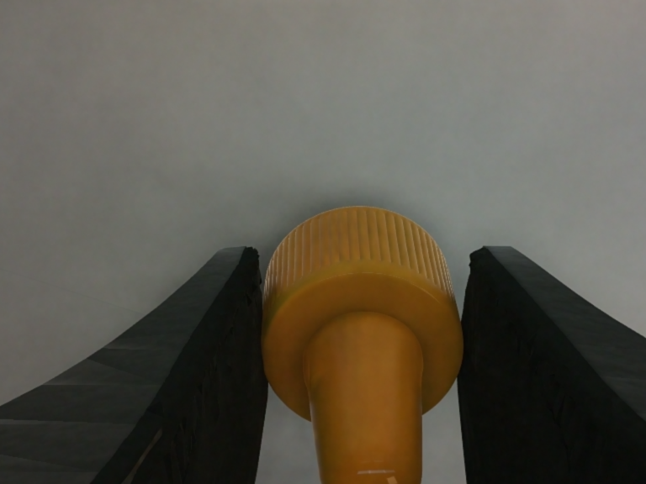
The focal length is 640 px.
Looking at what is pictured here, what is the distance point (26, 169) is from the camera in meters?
0.114

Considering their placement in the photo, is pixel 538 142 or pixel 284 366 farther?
pixel 538 142

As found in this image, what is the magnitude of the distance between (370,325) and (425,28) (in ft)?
0.166

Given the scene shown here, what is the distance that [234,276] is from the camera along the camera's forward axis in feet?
0.272

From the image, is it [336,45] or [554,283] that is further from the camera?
[336,45]

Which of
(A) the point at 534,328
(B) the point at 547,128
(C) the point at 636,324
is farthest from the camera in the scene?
(C) the point at 636,324

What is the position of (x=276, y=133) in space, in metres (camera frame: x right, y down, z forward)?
(-0.008, -0.019, 0.111)

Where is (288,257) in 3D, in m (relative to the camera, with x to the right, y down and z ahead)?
(-0.005, 0.002, 0.097)

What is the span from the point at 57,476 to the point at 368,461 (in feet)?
0.117

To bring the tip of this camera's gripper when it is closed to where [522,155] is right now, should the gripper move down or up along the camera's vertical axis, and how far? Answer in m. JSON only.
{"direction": "up", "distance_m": 0.027}

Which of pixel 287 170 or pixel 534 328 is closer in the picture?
pixel 534 328

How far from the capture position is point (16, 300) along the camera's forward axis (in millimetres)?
127

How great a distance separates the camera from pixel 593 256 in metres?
0.126

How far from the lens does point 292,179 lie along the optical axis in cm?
11.6

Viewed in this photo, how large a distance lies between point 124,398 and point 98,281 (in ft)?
0.253

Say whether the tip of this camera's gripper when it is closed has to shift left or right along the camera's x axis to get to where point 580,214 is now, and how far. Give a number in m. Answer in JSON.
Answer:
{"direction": "right", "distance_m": 0.043}

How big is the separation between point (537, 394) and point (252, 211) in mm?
68

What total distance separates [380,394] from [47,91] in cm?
7.5

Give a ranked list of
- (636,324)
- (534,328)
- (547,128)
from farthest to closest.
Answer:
(636,324), (547,128), (534,328)

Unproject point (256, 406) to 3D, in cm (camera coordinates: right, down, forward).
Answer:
(-0.9, 2.2, 8.7)

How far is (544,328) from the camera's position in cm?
6.7

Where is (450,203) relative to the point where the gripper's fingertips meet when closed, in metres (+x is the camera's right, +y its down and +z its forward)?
(0.018, -0.018, 0.017)

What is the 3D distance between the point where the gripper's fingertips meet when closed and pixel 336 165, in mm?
28

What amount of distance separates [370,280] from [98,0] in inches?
2.41

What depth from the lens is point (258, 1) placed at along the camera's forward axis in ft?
0.330

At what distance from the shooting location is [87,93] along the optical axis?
0.107 metres

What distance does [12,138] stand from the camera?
11.1 cm
